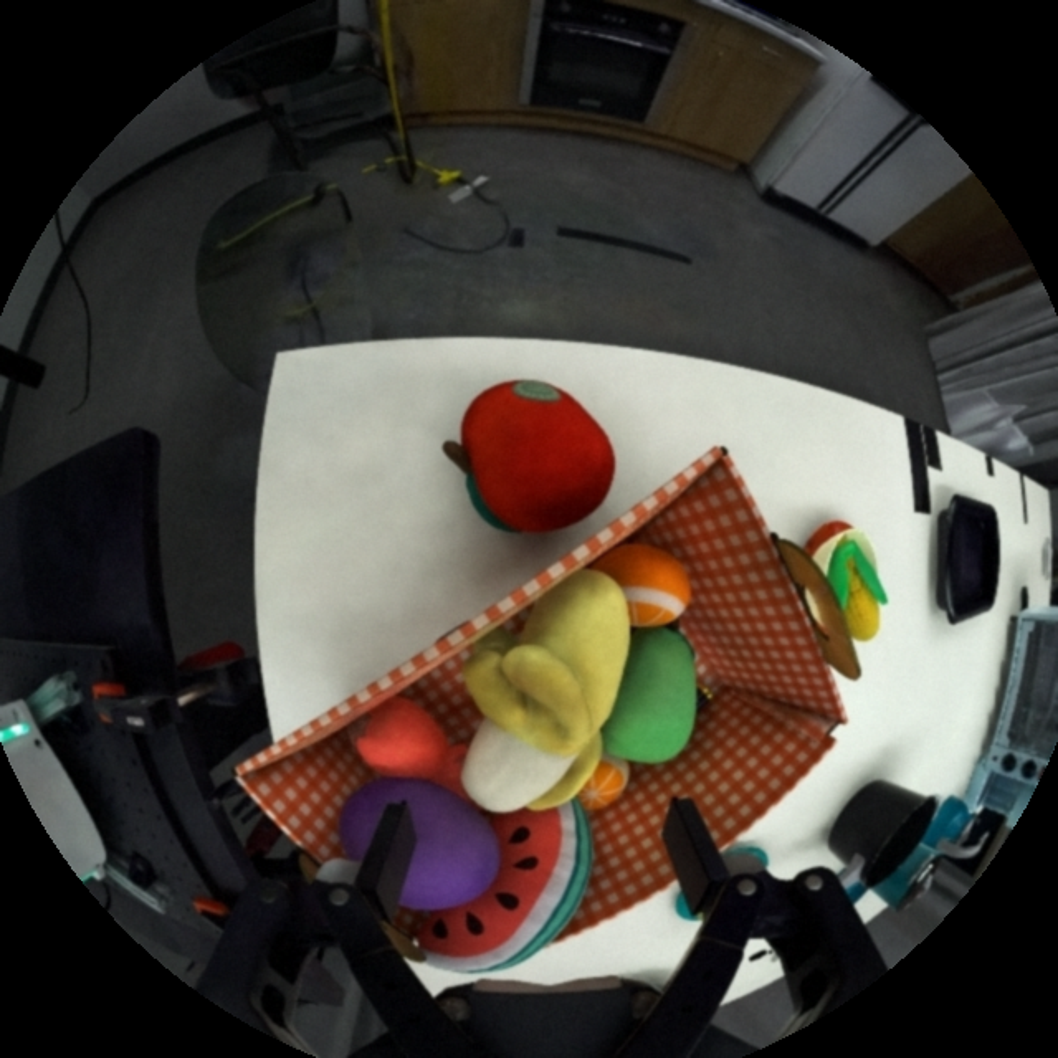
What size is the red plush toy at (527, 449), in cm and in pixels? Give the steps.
Actual span ≈ 7.5 cm
Edge pixels: (493, 387), (570, 525)
Span in the image = √((570 - 493)² + (525 - 387)²) = 158 px
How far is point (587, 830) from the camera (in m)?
0.163
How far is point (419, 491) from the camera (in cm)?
23.0
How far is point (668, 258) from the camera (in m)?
1.094
